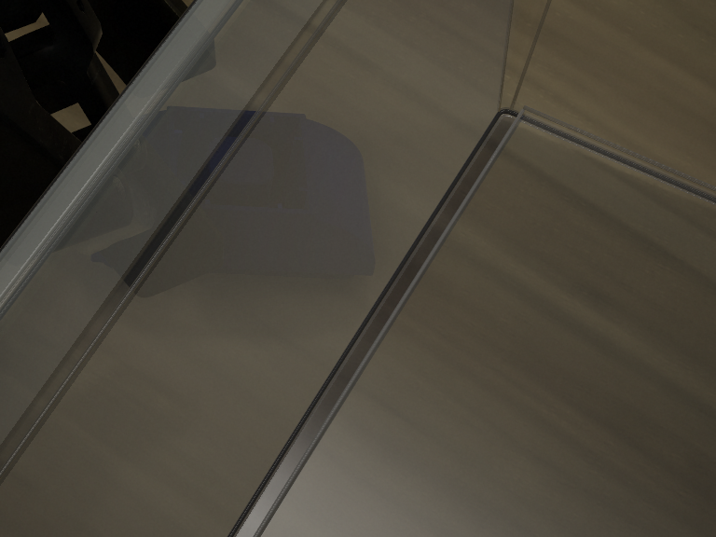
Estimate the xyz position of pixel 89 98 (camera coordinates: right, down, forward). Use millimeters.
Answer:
(-53, -34, 562)

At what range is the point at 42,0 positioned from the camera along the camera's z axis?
552mm

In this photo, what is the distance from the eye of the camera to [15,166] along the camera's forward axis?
0.530 meters

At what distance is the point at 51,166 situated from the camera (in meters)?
0.531

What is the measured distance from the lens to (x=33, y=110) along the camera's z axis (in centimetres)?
52.9

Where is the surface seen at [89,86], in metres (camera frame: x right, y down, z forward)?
(-0.053, -0.036, 0.561)

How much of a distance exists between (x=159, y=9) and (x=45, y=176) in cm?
10.3

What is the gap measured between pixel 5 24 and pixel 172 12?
7.7 centimetres

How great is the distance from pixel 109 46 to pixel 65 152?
103 mm

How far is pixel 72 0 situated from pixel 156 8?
0.073m

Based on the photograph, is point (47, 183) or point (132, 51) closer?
point (47, 183)

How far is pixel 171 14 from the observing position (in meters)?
0.629

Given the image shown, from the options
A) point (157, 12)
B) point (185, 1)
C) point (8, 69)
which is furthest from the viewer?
point (185, 1)

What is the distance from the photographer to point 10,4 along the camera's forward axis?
549 millimetres

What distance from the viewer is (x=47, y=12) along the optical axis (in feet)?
1.816

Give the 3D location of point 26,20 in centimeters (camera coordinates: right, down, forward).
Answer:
(-6.5, -4.9, 55.9)

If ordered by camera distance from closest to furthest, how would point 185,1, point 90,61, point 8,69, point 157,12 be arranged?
point 8,69, point 90,61, point 157,12, point 185,1

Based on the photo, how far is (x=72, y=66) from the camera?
0.559 m

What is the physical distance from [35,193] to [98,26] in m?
0.043

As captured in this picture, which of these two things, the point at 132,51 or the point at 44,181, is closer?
the point at 44,181

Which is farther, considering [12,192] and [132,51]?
[132,51]

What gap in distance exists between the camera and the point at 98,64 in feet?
1.864
